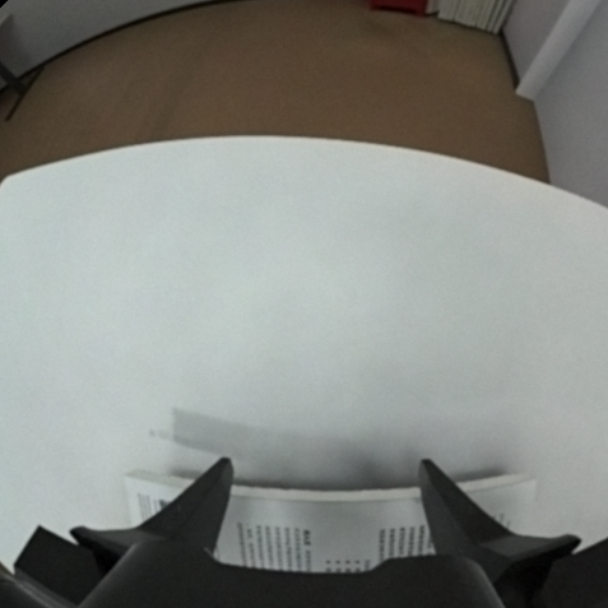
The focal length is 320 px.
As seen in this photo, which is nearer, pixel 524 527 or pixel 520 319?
pixel 524 527

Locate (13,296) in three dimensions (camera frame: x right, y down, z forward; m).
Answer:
(-0.337, -0.014, 0.257)

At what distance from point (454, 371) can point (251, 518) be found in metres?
0.162

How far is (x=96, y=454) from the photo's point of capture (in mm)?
214

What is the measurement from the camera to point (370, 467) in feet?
0.631

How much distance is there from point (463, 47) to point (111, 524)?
2023 millimetres

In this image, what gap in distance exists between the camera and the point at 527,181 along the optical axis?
0.217 m

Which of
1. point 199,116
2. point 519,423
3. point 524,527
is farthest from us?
point 199,116

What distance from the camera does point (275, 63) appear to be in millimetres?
1157

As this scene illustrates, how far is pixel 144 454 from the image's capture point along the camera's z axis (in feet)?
0.690

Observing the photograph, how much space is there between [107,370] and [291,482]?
0.173 metres

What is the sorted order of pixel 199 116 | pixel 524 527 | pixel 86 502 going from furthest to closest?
pixel 199 116 > pixel 86 502 > pixel 524 527

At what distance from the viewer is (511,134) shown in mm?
980

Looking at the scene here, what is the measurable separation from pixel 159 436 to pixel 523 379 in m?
0.280

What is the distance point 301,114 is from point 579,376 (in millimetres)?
1221

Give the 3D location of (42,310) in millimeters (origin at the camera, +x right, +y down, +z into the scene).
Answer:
(-268, 2, 246)

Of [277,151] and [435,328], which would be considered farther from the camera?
[277,151]

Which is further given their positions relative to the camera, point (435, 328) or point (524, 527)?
point (435, 328)

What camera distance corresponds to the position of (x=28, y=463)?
0.725 feet

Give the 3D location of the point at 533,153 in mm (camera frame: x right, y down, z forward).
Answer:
(924, -645, 956)

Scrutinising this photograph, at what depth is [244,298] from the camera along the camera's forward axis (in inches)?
8.77

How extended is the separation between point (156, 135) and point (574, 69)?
68.31 inches

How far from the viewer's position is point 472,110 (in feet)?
3.334
